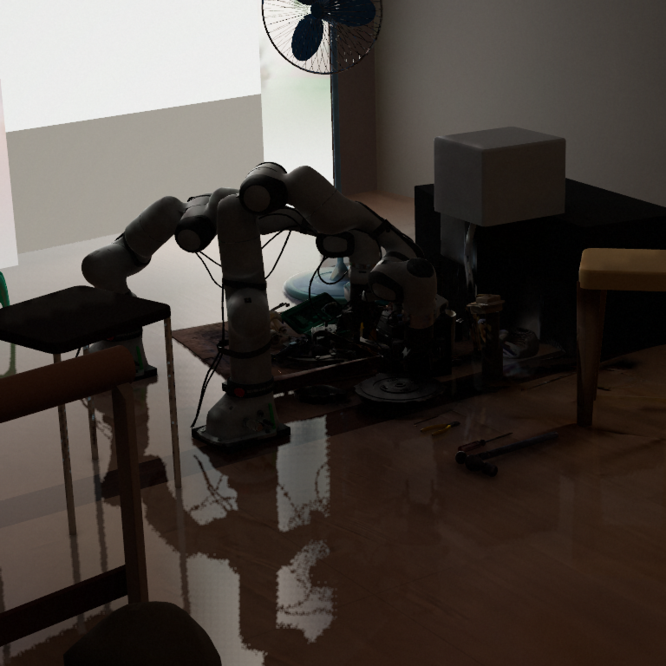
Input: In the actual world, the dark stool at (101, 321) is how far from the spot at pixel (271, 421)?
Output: It comes to 0.69 m.
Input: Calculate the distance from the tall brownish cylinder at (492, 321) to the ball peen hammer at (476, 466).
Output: Around 0.71 m, point to point.
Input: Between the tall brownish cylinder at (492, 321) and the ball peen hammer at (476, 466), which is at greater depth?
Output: The tall brownish cylinder is further.
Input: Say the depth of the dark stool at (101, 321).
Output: 3.53 m.
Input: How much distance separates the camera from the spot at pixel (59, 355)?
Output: The camera is 3.39 m from the spot at pixel (59, 355).
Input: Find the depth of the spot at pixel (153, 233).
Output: It's about 4.34 m away.
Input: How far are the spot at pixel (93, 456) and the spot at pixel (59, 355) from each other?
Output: 0.62 m or so.
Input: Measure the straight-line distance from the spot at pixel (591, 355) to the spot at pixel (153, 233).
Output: Estimated: 1.28 m.
